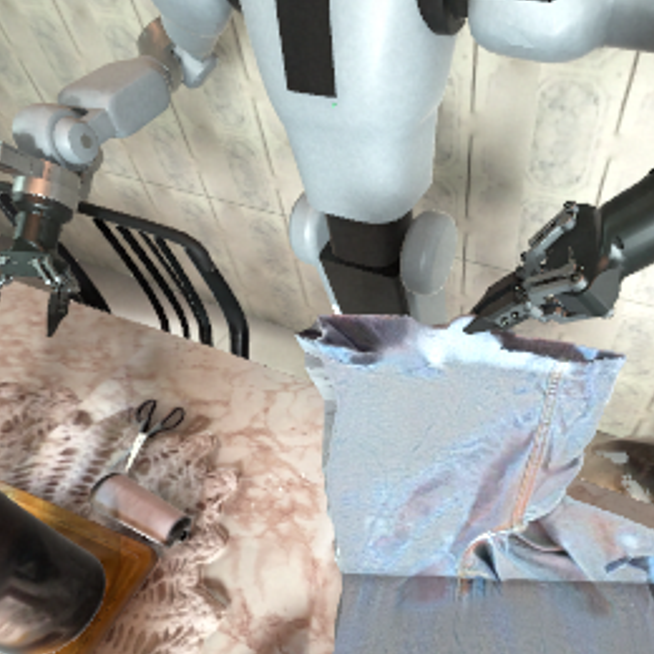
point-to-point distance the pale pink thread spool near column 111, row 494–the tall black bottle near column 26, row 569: 16 cm
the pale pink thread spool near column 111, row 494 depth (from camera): 67 cm
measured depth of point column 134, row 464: 76 cm
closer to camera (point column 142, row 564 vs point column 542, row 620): point column 542, row 620
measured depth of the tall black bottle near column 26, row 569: 51 cm
